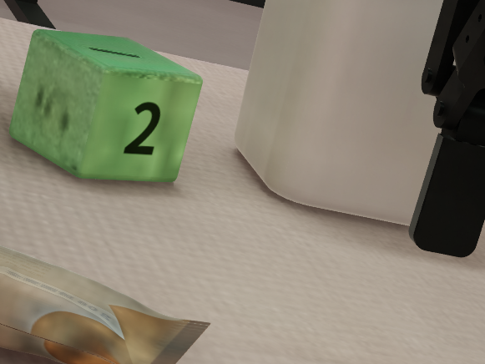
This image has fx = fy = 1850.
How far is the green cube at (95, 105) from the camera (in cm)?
104.1
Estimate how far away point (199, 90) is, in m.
1.05
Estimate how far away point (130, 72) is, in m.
1.01
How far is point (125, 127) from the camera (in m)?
1.02
